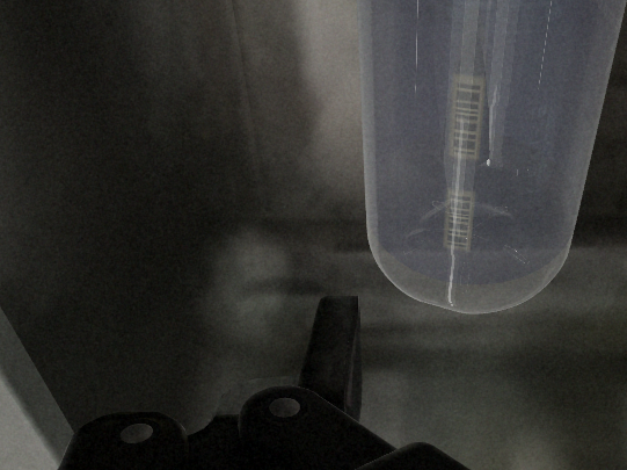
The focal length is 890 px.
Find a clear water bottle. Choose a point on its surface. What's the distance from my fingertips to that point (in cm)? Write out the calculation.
Where the fingertips would meet: at (583, 310), depth ≈ 17.4 cm
Clear water bottle: at (494, 121), depth ≈ 23.0 cm
Ahead = object depth - fingertip depth = 23.0 - 17.4 = 5.6 cm
Right of the fingertips ≈ -1.1 cm
Down from the fingertips ≈ -4.7 cm
Distance = sqrt(ahead^2 + right^2 + down^2) = sqrt(5.6^2 + (-1.1)^2 + (-4.7)^2) = 7.4 cm
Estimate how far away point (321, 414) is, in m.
0.115
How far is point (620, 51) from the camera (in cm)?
30.0
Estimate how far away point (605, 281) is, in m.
0.375
